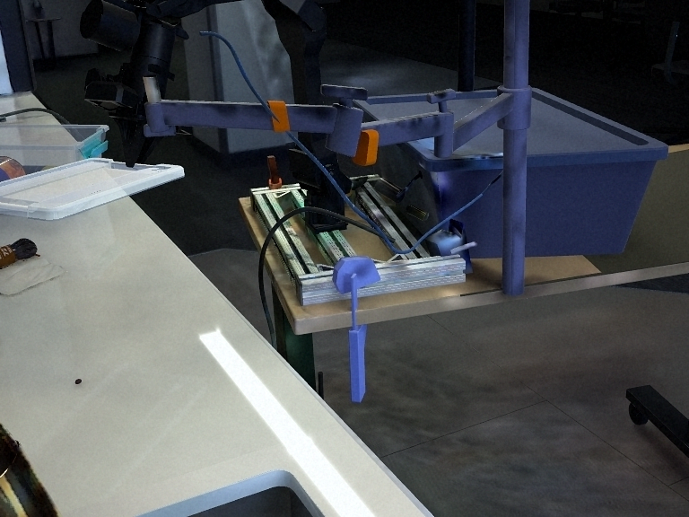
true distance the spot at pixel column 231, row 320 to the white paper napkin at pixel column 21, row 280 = 1.2 feet
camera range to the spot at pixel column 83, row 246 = 4.6 feet
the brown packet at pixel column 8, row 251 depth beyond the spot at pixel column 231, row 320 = 0.6 feet
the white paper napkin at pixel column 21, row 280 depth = 4.2 feet
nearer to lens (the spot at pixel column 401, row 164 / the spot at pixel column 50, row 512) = The spot at pixel column 50, row 512
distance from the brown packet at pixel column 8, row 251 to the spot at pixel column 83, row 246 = 0.4 feet
